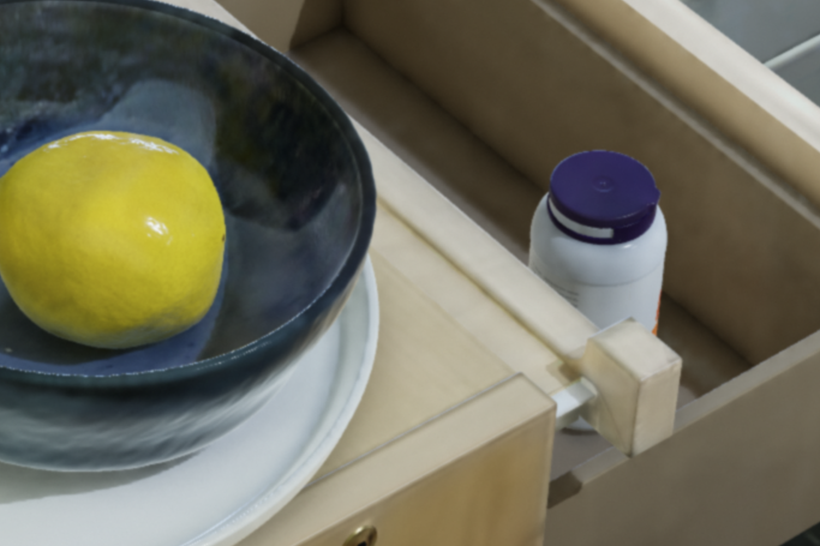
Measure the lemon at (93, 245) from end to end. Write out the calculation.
True size ≈ 7.2 cm
Edge pixels: (3, 282), (218, 196)
Size in the image = √((218 - 3)² + (282 - 196)²) = 232 px
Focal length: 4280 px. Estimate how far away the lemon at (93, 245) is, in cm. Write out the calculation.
Distance from the camera = focal length × true size / size in the image = 4280 × 7.2 / 232 = 132.8 cm
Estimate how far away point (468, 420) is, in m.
1.362
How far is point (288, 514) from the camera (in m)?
1.326
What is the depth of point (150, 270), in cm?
132.2
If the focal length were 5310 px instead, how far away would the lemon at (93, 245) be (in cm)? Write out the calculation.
Distance from the camera = focal length × true size / size in the image = 5310 × 7.2 / 232 = 164.8 cm
